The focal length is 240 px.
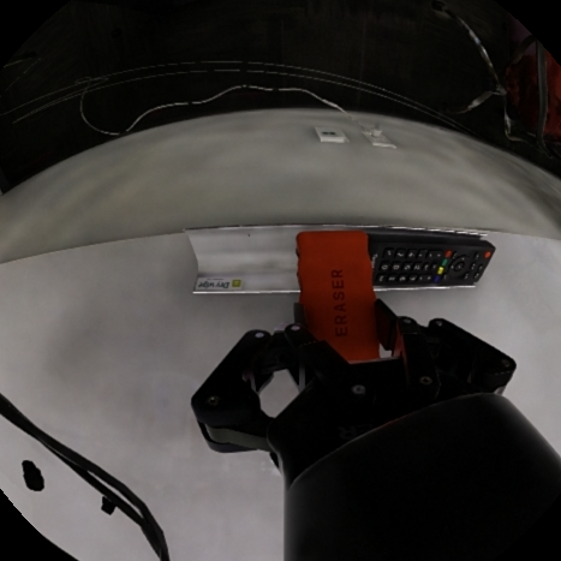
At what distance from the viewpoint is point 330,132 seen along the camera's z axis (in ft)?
1.831

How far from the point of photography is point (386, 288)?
216 mm

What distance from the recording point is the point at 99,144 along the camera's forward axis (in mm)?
765

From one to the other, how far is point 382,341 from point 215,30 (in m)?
1.110

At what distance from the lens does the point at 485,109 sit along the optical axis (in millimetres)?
688

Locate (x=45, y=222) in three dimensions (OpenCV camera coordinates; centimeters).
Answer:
(-60.1, -14.6, 39.5)

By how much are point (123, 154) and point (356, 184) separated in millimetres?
720

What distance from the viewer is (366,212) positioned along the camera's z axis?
1.119 ft

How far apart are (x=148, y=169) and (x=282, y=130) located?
377mm

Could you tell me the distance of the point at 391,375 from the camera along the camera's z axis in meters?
0.084

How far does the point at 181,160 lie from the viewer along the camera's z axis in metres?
0.490

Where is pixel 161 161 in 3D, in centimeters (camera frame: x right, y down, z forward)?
(-29.6, -29.5, 50.1)

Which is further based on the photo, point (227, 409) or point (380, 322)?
point (380, 322)

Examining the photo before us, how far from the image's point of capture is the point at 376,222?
32.5 centimetres

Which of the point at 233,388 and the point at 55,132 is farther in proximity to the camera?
the point at 55,132

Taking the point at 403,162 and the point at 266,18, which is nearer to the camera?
the point at 403,162

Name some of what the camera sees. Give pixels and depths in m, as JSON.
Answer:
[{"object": "black remote control", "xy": [391, 264], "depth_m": 0.199}]

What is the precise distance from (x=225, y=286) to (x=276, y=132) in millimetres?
542
